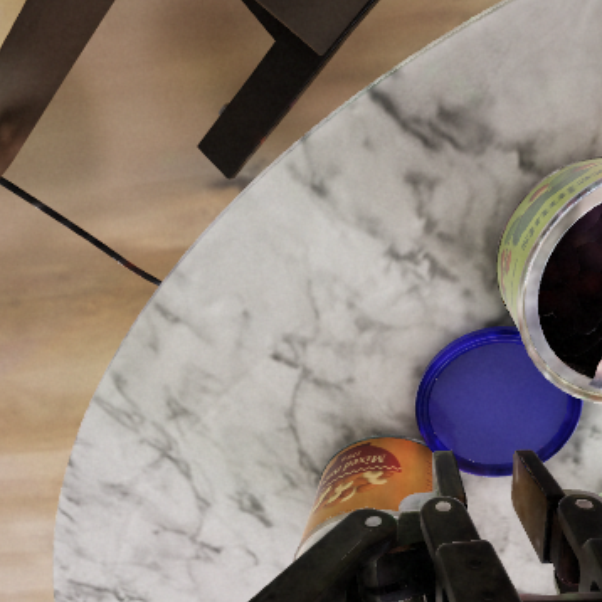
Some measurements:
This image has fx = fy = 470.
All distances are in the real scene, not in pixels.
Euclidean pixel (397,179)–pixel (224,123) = 726 millimetres
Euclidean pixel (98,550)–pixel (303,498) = 152 millimetres
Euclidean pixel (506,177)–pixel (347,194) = 69 millimetres
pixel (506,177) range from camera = 199 millimetres
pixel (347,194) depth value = 219 millimetres
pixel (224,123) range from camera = 886 millimetres
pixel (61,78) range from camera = 360 millimetres
